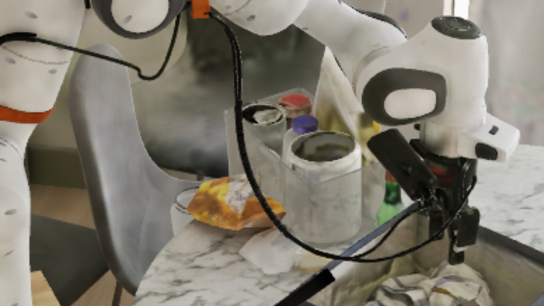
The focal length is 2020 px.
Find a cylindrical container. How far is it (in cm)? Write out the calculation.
Location: (344, 152)
Opposite edges: (289, 166), (357, 143)
Size in pixels = sqrt((357 - 289)^2 + (166 - 143)^2) = 72 px
Actual size ≈ 11.1 cm
Distance from the camera = focal length * actual size / size in pixels = 2020 * 11.1 / 72 = 311.4 cm
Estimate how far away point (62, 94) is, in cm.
449.5
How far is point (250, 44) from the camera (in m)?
4.127
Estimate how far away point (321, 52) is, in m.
4.080
